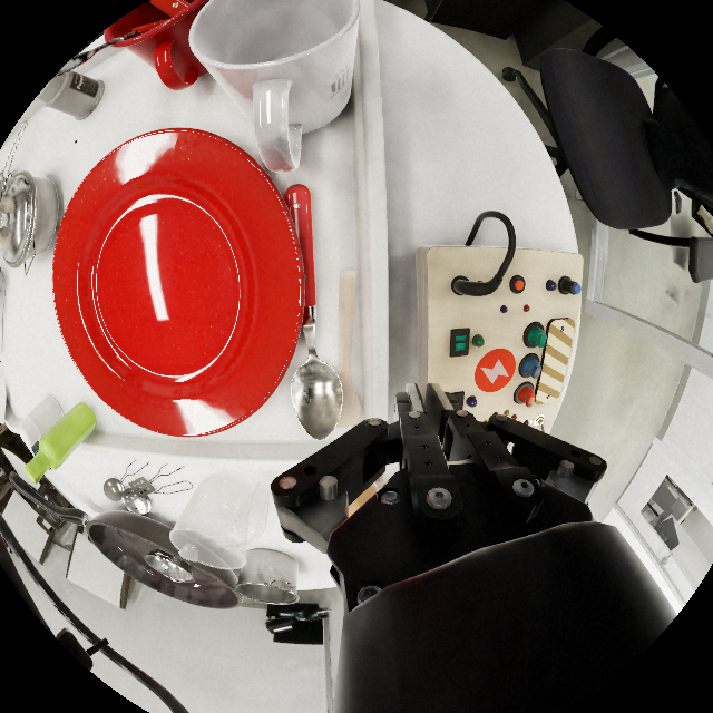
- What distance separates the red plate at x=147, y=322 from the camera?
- 20 cm.
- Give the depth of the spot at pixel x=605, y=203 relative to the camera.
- 40 cm.
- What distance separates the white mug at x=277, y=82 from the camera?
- 8 cm.
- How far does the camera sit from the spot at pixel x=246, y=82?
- 8 cm.
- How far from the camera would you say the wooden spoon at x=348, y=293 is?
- 20 cm.
